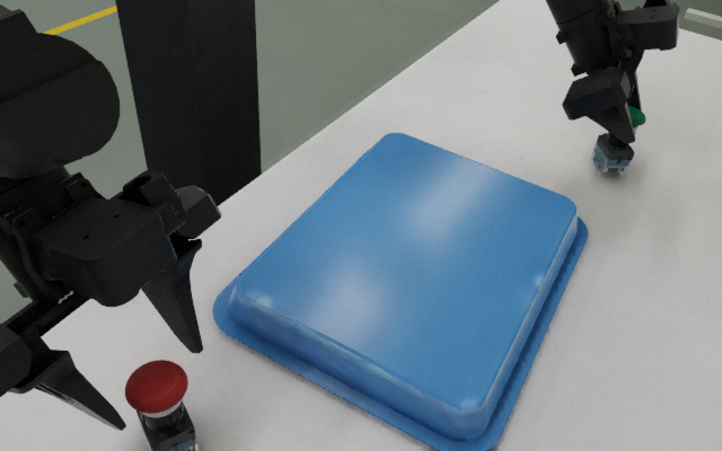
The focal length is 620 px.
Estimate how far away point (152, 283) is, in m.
0.41
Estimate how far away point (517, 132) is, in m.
0.81
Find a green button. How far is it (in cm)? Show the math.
Pixel: (621, 157)
Endpoints: (593, 148), (628, 165)
Size in the image = √((628 - 593)² + (165 - 148)²) = 39 px
Physical size ≈ 4.7 cm
Distance from the camera = focal length · physical size / size in the image = 620 · 4.7 / 39 = 74.7 cm
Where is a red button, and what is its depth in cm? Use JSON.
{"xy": [160, 425], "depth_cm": 41.1}
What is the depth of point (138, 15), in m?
0.87
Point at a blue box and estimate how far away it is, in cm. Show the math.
Pixel: (382, 253)
Endpoints: (301, 215), (540, 344)
Size in the image = √((540 - 301)² + (344 - 215)²) = 272 px
Physical size ≈ 25.1 cm
Distance from the camera = focal length · physical size / size in the image = 620 · 25.1 / 272 = 57.2 cm
